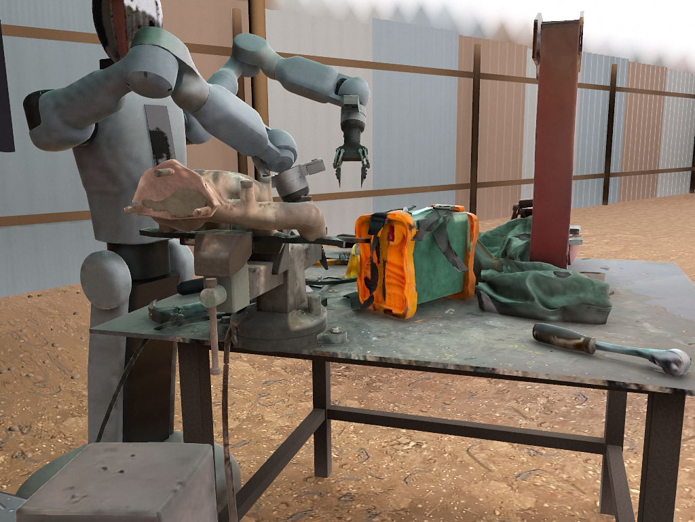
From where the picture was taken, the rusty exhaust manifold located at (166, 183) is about eighty-six centimetres away.
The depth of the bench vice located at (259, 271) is one hundred two centimetres.
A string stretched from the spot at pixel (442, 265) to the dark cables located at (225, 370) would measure fifty-one centimetres.
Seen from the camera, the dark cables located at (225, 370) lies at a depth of one hundred twelve centimetres.
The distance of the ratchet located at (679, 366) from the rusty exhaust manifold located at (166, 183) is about eighty-one centimetres.
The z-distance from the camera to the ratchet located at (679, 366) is ninety-four centimetres.
